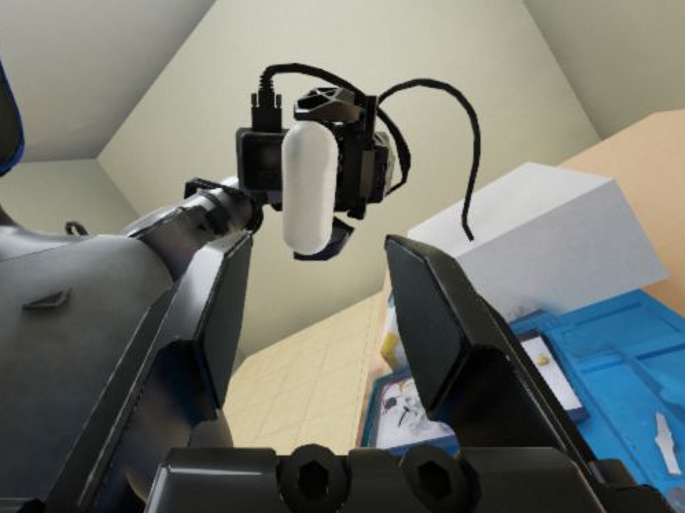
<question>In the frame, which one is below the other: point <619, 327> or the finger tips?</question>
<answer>point <619, 327></answer>
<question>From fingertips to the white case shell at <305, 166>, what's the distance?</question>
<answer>0.036 meters</answer>
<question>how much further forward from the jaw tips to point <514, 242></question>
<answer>0.164 meters</answer>
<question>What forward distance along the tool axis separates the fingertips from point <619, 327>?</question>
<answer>0.087 meters</answer>
